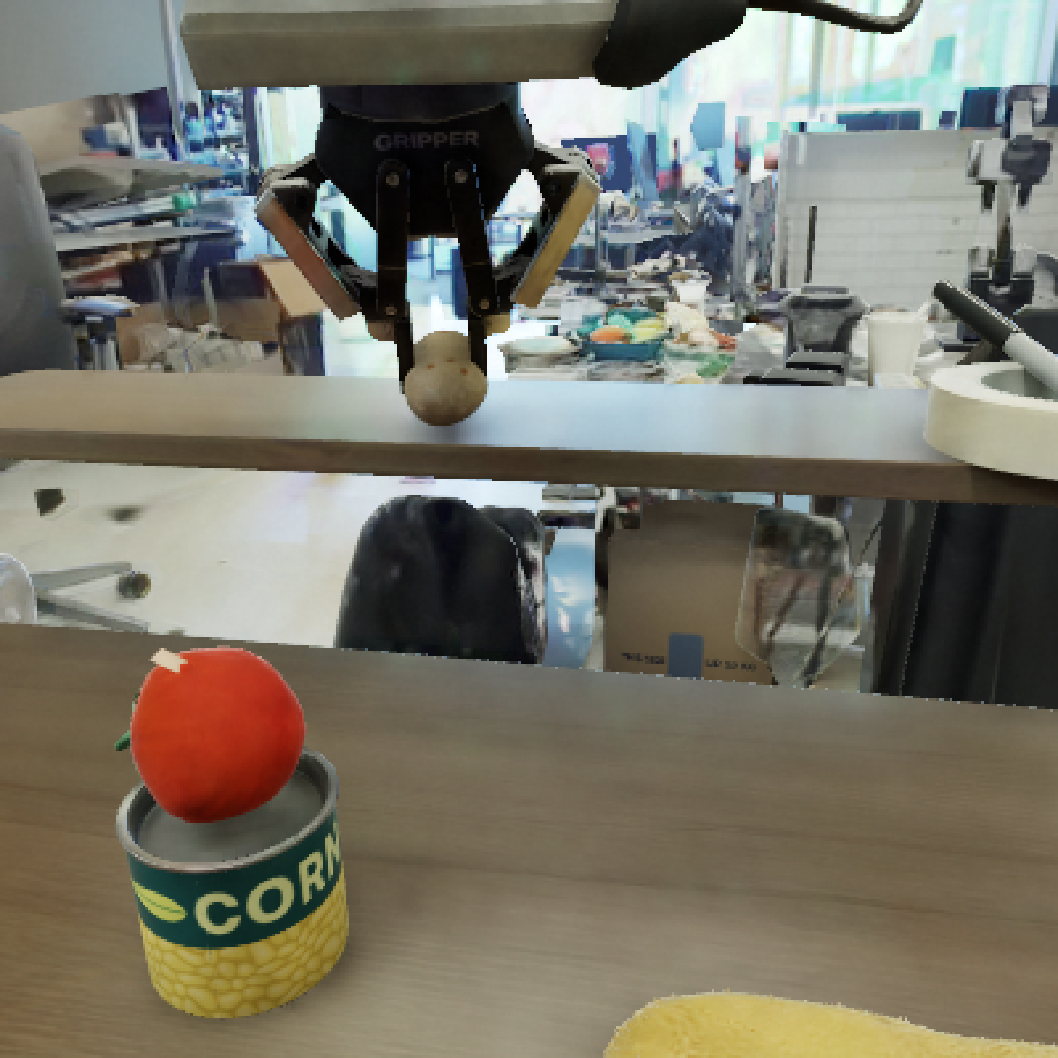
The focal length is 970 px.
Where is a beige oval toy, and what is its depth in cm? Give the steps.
Pixel: (435, 371)
Edges: (405, 397), (473, 363)
Size in the image = sqrt((473 - 405)^2 + (397 - 363)^2) = 76 px
Actual size ≈ 3.3 cm
Depth = focal length * actual size / size in the image = 970 * 3.3 / 76 = 42.1 cm
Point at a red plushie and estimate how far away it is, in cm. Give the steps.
Pixel: (223, 707)
Edges: (179, 817), (249, 650)
Size in the image = sqrt((249 - 179)^2 + (817 - 650)^2) = 181 px
Actual size ≈ 5.0 cm
Depth = focal length * actual size / size in the image = 970 * 5.0 / 181 = 26.8 cm
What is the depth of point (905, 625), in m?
1.123
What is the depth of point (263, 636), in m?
2.119
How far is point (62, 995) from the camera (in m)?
0.300
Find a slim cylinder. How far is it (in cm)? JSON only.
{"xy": [1030, 358], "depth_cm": 39.8}
